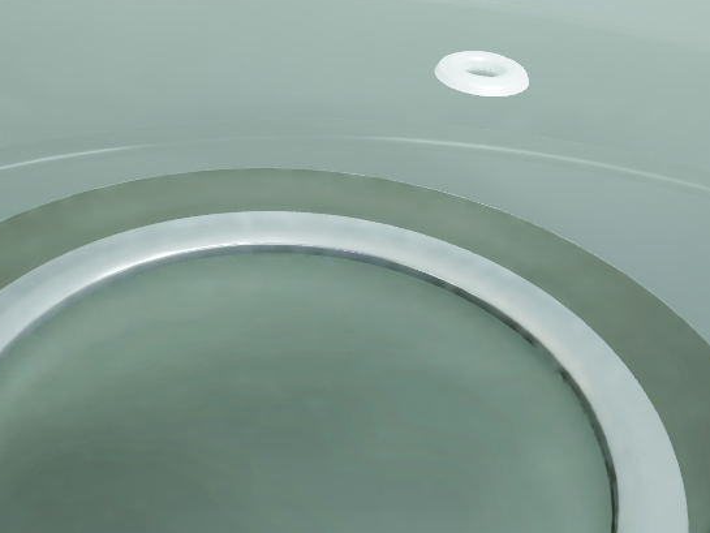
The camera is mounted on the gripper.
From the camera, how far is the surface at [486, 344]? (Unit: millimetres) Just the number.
72
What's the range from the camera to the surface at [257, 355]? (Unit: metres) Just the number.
0.070
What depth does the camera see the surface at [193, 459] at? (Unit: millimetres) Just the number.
65
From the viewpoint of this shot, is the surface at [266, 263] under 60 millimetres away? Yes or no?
No
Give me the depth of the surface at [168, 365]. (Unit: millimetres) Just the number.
69
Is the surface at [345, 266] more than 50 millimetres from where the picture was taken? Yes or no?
Yes
